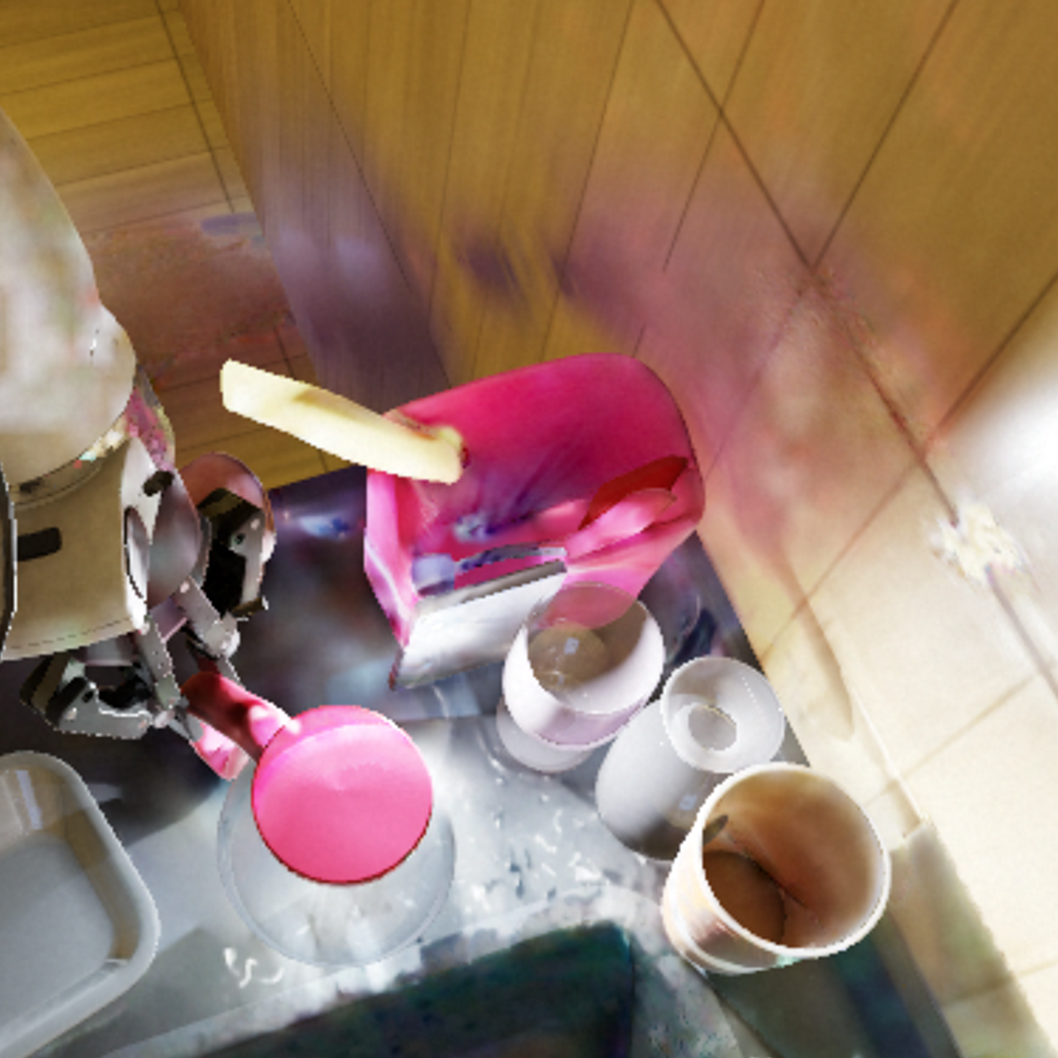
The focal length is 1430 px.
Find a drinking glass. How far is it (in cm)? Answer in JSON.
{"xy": [610, 639], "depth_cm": 72.0}
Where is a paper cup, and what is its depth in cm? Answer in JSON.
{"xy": [797, 873], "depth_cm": 70.5}
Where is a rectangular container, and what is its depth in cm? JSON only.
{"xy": [9, 929], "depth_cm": 71.0}
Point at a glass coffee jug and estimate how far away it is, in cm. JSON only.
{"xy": [314, 867], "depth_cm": 61.6}
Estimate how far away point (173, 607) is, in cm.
62.6
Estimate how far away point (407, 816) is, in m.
0.63
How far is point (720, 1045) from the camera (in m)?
0.70
